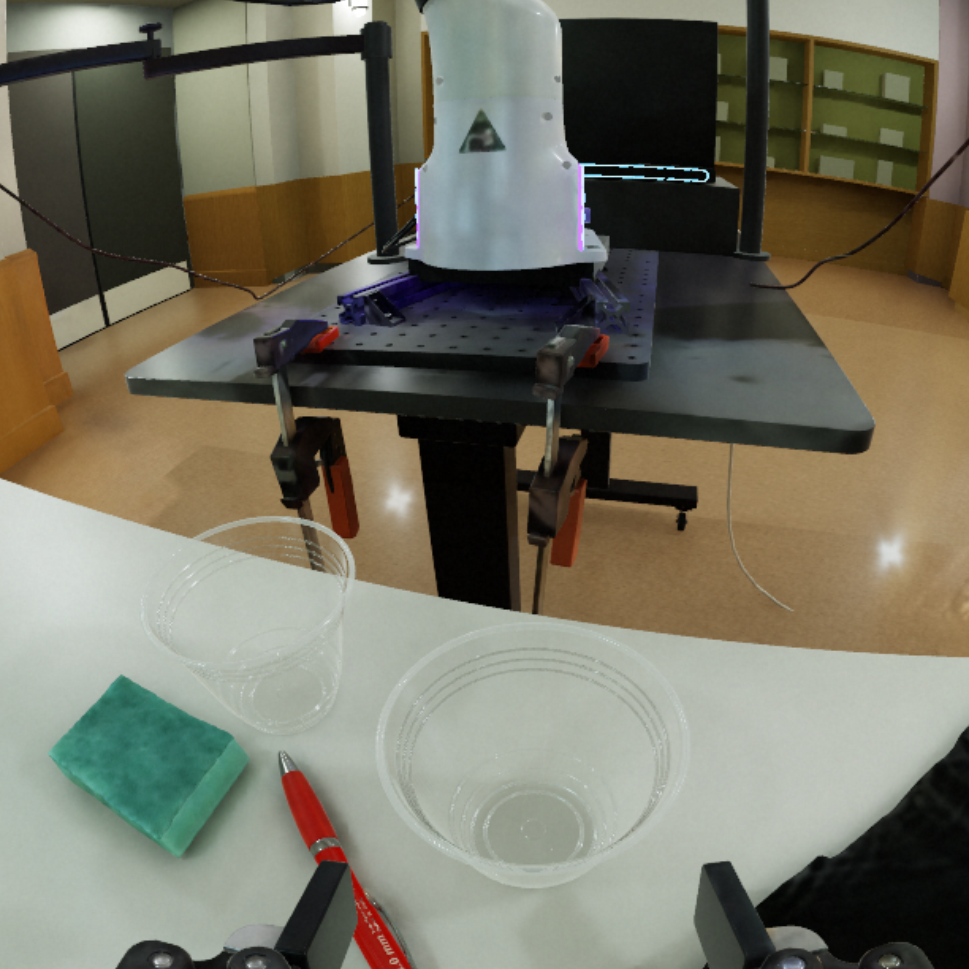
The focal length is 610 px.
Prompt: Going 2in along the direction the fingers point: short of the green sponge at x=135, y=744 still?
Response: Yes

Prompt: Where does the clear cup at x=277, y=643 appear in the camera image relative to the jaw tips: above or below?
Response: Above

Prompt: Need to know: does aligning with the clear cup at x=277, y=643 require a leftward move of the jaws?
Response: Yes

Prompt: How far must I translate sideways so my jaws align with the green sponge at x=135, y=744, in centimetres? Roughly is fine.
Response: Left: 17cm

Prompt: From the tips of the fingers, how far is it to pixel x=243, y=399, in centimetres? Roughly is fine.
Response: About 39cm

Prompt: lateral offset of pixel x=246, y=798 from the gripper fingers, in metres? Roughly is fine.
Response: Left: 0.12m

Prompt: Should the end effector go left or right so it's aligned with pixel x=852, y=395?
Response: Right

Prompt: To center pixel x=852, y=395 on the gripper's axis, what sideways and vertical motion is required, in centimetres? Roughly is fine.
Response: Right: 23cm; up: 16cm

